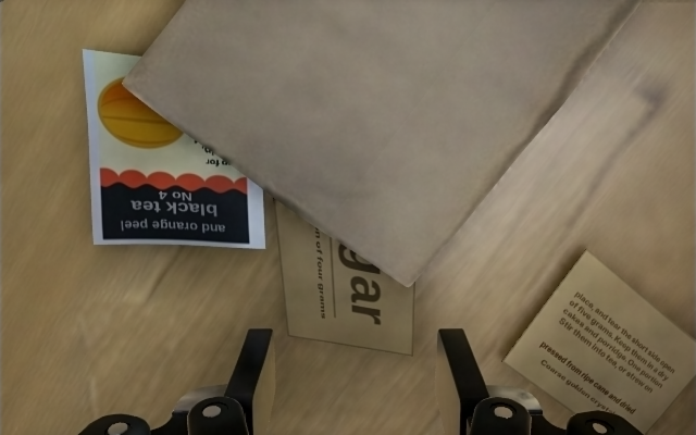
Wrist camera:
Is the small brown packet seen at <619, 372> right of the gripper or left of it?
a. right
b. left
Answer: a.
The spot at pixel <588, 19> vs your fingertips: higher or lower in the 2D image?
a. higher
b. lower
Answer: a.
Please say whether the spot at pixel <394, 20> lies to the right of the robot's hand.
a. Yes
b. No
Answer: a.
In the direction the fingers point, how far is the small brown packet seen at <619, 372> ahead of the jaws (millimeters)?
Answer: 20 millimeters
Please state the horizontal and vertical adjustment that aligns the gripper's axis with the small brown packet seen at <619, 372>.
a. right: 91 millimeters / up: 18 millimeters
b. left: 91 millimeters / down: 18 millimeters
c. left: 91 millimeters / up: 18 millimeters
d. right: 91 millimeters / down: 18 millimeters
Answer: d.
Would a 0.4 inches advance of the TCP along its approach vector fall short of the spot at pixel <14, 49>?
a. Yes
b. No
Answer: a.
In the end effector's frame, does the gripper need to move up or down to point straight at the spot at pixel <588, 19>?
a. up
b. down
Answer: a.
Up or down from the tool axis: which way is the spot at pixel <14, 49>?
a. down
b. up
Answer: b.
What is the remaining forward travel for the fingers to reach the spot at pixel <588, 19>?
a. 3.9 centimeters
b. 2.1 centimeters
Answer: b.
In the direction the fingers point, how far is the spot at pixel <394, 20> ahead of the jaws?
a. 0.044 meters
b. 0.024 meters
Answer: b.
